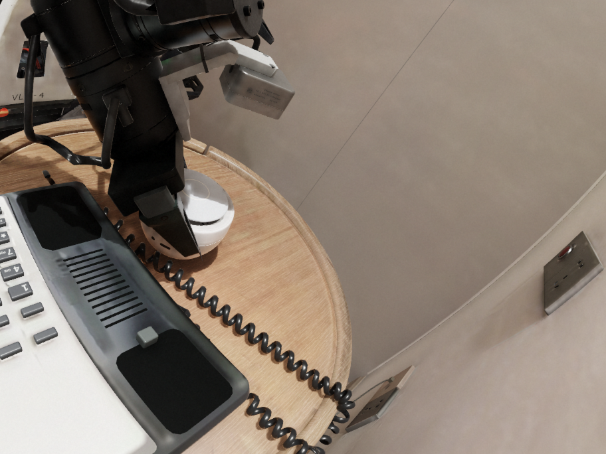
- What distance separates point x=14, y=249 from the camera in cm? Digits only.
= 16.1
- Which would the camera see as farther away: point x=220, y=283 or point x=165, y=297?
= point x=220, y=283
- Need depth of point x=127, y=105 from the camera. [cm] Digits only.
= 16.6
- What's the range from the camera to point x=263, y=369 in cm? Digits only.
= 25.8
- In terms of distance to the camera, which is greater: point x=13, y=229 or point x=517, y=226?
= point x=517, y=226
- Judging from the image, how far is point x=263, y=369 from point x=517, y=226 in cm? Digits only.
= 65.5
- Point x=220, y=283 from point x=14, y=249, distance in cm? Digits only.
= 17.5
